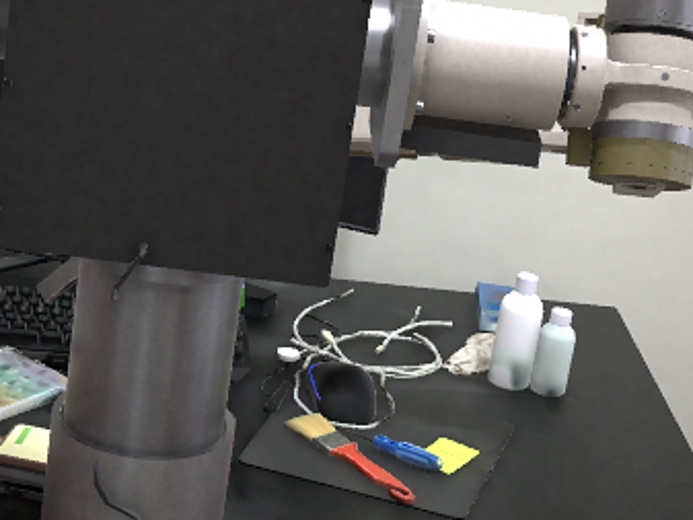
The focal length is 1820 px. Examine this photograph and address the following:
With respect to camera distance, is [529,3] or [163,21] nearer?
[163,21]

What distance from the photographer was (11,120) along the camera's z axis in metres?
1.383

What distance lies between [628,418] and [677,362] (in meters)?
0.471

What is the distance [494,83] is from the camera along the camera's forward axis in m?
1.424

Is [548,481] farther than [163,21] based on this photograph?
Yes

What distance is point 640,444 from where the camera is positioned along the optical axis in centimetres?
210.9

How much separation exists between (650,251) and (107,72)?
134.2 centimetres

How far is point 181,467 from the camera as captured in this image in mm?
1508

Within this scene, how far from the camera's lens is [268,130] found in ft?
4.565

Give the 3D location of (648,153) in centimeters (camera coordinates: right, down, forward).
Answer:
(23.9, -8.4, 143.2)

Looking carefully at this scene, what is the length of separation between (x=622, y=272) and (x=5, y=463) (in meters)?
1.075

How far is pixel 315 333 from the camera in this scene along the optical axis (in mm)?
2279

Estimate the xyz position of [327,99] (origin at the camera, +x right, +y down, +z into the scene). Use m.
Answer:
(-0.014, -0.122, 1.384)

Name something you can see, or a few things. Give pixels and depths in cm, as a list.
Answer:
- white bottle [511,360]: 218.6 cm
- black mouse [348,395]: 203.8 cm

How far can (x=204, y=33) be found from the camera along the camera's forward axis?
136.3cm

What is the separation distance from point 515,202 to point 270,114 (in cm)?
117.6

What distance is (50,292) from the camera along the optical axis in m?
1.944
